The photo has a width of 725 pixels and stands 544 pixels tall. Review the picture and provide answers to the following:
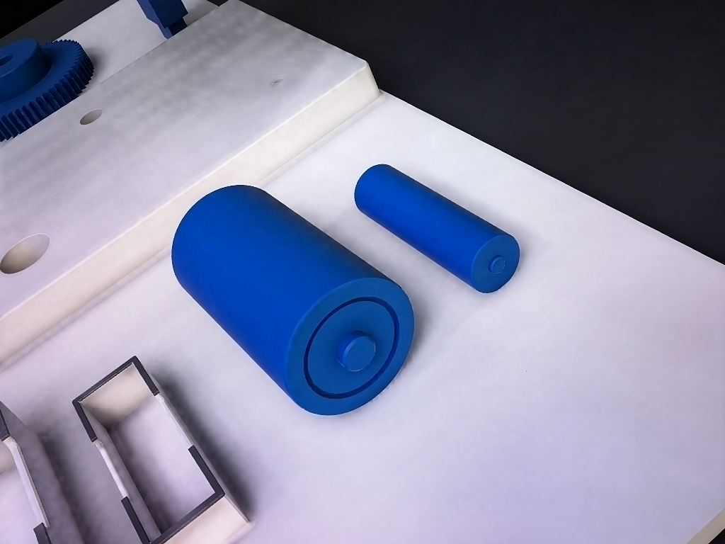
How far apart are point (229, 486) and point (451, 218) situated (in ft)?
0.257

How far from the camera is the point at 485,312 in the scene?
0.644 ft

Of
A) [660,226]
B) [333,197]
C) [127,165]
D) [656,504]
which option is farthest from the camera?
[127,165]

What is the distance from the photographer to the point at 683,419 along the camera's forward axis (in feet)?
0.525

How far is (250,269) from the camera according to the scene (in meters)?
0.185

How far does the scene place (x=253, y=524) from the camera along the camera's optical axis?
17.8cm

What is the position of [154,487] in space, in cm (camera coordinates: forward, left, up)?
(19.4, 4.7, -4.9)

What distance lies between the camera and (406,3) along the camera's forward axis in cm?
33.4

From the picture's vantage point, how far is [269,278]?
0.180 m

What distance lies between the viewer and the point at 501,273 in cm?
19.8

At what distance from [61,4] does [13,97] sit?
0.145 metres

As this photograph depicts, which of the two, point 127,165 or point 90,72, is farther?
point 90,72

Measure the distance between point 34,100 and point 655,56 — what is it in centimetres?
24.2

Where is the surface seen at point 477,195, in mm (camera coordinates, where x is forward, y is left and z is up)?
(226, -30, 20)

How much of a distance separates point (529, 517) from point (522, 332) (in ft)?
0.146

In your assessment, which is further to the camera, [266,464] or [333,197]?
[333,197]

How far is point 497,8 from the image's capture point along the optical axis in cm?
30.6

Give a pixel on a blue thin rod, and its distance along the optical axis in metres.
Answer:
[423,212], 0.206 metres

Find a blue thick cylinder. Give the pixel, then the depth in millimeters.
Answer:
[244, 234], 193 millimeters
